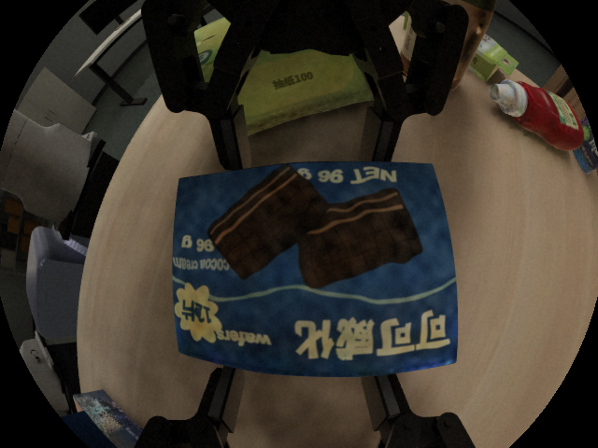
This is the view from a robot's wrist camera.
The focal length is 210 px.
distance from the blue cookie package located at (281, 287) to the spot at pixel (469, 106) is roughly 9.1 inches
The estimated depth of the blue cookie package located at (281, 287) from the camera is 2.9 inches.
The depth of the spot at pixel (212, 343) is 2.9 inches.
Out of the spot at pixel (469, 106) and the spot at pixel (391, 296), closest to the camera is the spot at pixel (391, 296).
The segment joining the spot at pixel (394, 36) and the spot at pixel (309, 136) has a length of 8.0 inches.
Seen from the camera, the spot at pixel (416, 315) lies at a depth of 2.6 inches.
Comparing the spot at pixel (417, 413) and the spot at pixel (394, 36), the more distant object is the spot at pixel (394, 36).
From the viewpoint of this photo, the spot at pixel (309, 136) is 6.0 inches away.
